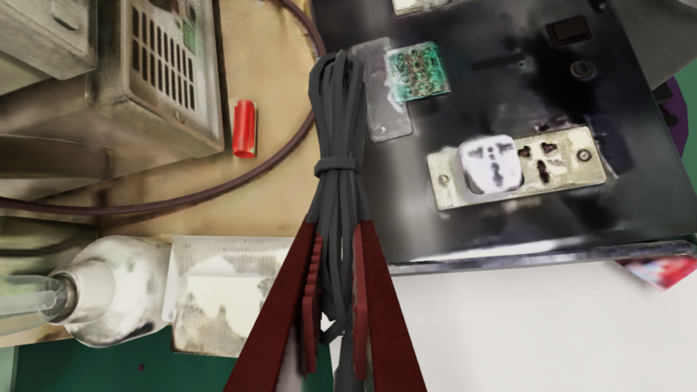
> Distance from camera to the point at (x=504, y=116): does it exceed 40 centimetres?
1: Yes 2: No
2
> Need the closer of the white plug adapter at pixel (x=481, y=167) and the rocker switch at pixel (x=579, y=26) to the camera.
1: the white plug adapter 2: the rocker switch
1
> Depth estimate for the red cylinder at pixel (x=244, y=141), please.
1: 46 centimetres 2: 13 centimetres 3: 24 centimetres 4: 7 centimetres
3
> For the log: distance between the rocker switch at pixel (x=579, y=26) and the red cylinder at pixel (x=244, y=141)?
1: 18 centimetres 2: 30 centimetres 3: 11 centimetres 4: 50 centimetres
2
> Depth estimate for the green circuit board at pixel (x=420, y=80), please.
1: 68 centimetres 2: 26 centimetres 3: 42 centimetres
2
